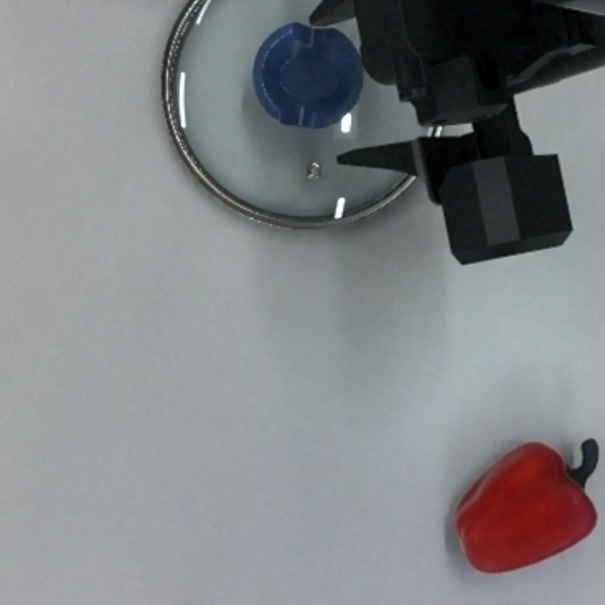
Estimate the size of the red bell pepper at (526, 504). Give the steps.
Real span ≈ 7.8 cm
Opposite edges: (455, 528), (585, 485)
Apparent span = √((585 − 455)² + (528 − 485)²) = 137 px
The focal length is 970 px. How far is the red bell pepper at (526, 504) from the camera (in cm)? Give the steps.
Depth = focal length × real span / apparent span = 970 × 7.8 / 137 = 55.2 cm
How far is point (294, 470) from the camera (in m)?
0.578
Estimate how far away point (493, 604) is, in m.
0.585
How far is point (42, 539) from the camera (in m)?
0.566
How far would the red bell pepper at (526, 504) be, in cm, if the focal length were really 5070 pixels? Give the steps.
Depth = focal length × real span / apparent span = 5070 × 7.8 / 137 = 288.7 cm
